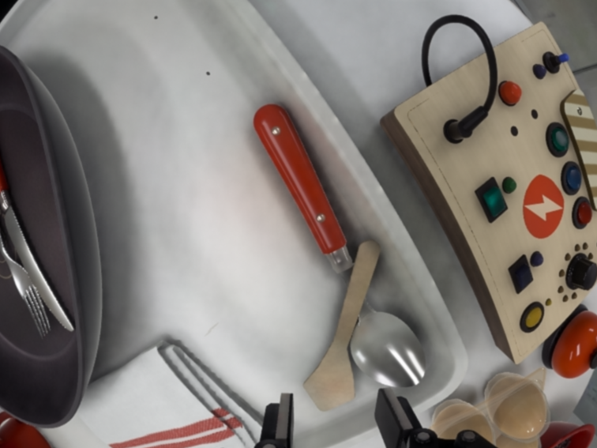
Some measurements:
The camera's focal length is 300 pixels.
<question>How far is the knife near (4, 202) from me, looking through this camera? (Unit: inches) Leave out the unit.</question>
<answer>5.9</answer>
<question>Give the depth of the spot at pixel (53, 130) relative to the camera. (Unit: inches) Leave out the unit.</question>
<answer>4.3</answer>
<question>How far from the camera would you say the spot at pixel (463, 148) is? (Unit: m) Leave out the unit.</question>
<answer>0.133</answer>
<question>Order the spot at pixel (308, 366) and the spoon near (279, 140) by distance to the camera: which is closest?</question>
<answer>spoon near (279, 140)</answer>
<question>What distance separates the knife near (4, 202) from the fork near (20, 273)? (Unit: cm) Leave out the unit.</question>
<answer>6.0</answer>
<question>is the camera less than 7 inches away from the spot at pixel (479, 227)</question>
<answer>Yes</answer>
